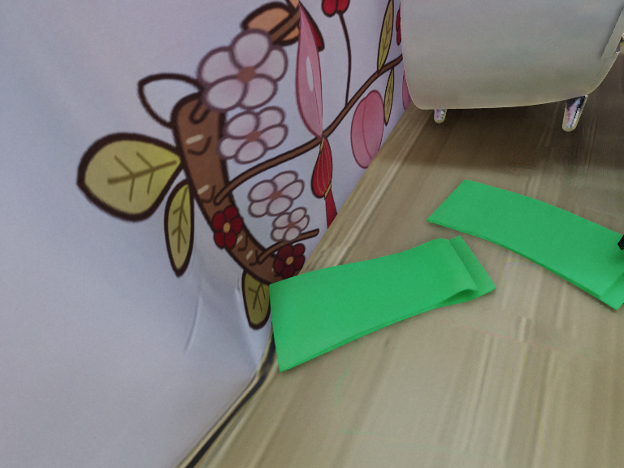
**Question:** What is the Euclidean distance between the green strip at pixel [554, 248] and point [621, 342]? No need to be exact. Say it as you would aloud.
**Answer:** seven centimetres

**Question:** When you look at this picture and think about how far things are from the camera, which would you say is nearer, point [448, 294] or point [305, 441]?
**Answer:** point [305, 441]

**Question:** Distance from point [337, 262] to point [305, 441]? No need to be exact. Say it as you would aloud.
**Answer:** thirteen centimetres

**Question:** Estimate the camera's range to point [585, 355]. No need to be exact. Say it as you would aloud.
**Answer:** twenty-one centimetres

